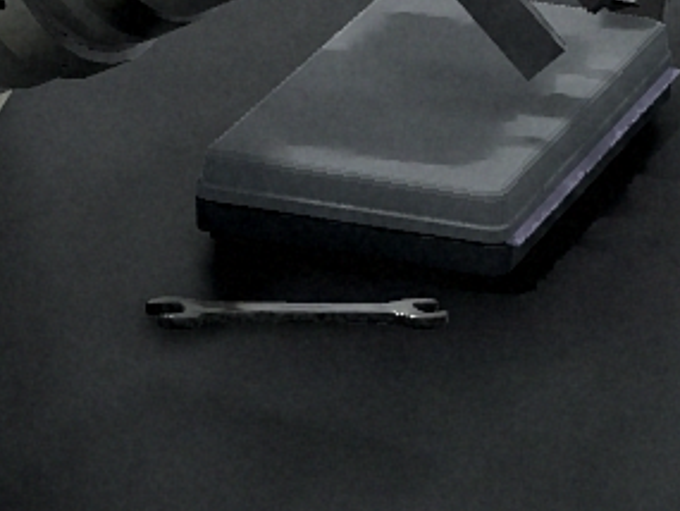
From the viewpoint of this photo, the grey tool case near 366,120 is 2.3 m away.
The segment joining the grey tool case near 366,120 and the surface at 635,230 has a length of 0.1 m.
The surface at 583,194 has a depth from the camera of 2.4 m.
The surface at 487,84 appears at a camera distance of 2.4 m.
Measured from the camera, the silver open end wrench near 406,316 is 2.2 m away.
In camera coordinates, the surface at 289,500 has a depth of 2.1 m.
